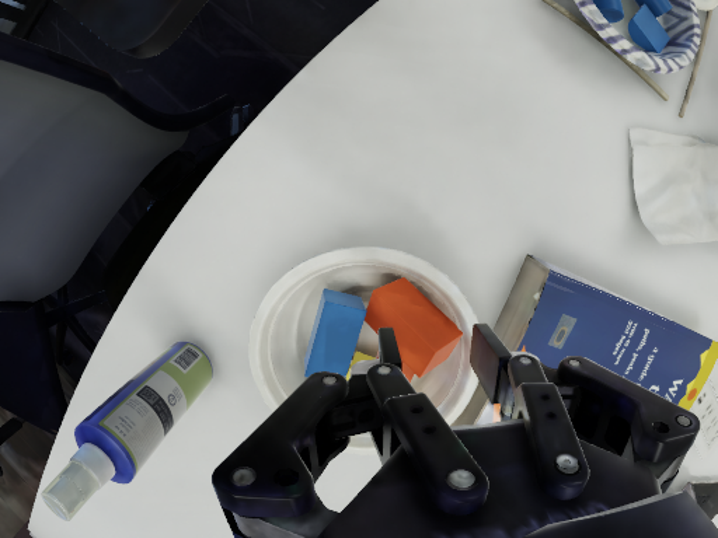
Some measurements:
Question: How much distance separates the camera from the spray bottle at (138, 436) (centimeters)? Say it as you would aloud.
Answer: nineteen centimetres

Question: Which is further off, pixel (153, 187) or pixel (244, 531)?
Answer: pixel (153, 187)

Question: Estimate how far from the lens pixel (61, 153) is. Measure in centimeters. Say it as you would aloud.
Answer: twenty-eight centimetres

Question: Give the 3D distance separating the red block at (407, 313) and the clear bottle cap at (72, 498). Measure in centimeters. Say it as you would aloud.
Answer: twenty-four centimetres

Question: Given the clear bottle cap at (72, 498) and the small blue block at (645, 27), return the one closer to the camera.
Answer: the clear bottle cap

